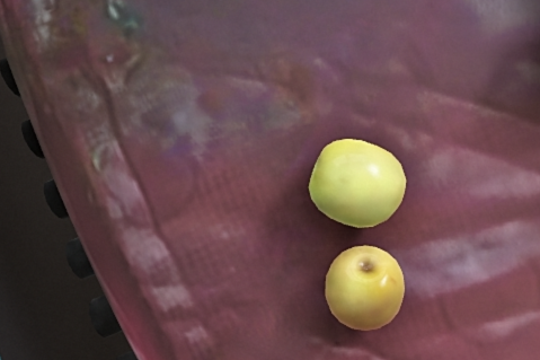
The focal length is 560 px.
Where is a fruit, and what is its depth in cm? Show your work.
Pixel: (346, 192)
Opposite edges: (314, 168), (402, 200)
Size in pixels = √((402 - 314)² + (200 - 168)²) = 94 px
Actual size ≈ 3.2 cm
Distance from the camera = focal length · actual size / size in pixels = 560 · 3.2 / 94 = 19.1 cm
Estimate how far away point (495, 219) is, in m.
0.22
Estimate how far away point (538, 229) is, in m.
0.22
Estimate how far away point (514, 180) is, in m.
0.22
